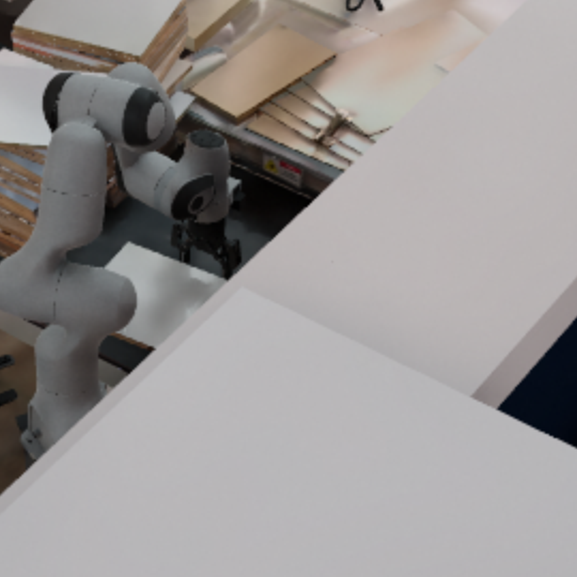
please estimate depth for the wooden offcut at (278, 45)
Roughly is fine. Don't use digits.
Four hundred eighty-six centimetres

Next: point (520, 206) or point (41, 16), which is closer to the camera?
Point (520, 206)

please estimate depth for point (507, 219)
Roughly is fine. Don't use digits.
Three hundred fifty-five centimetres

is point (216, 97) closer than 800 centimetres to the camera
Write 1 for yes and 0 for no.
1

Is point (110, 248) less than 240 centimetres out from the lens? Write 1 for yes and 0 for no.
0

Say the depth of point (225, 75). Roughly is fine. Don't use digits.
Four hundred seventy-seven centimetres

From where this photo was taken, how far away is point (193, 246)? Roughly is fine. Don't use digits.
Four hundred fifty-seven centimetres

